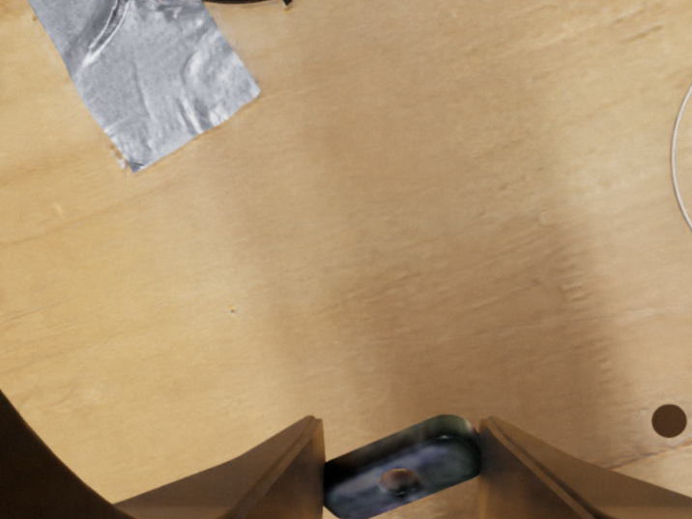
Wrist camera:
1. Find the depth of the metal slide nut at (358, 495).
0.136 m
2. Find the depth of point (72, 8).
0.281 m
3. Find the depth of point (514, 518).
0.102 m
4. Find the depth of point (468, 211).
0.259 m
